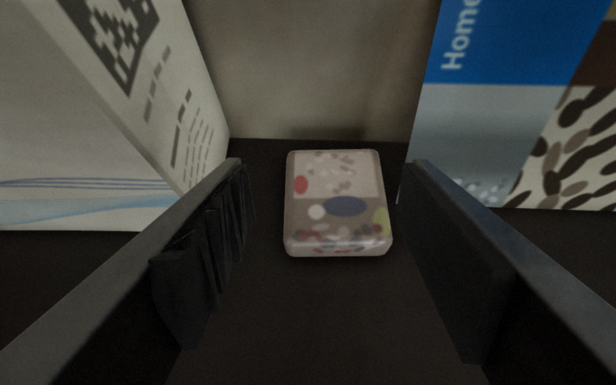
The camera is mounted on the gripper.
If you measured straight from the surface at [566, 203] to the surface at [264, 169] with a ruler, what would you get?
It comes to 17.7 cm.
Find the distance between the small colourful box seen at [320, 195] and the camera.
Looks like 15.0 cm.
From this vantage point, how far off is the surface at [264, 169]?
Somewhere near 18.5 cm.
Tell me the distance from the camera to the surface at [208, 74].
Somewhere near 15.5 cm.
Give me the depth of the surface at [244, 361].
Approximately 13.0 cm.
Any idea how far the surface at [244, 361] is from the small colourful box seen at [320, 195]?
About 8.6 cm, straight-line.
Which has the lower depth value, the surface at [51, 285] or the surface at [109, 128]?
The surface at [109, 128], by the look of it.
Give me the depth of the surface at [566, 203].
Maybe 16.2 cm.
